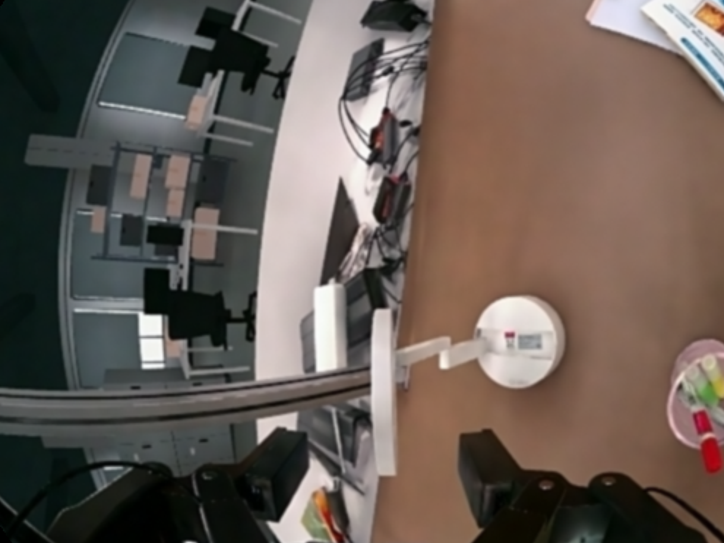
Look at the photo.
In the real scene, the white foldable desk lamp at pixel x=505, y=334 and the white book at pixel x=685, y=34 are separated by 47.0 centimetres, point to point.
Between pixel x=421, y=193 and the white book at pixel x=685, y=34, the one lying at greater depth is pixel x=421, y=193.
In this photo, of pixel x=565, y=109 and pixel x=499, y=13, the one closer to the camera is pixel x=565, y=109.
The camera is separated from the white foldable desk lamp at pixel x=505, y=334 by 38.7 centimetres.
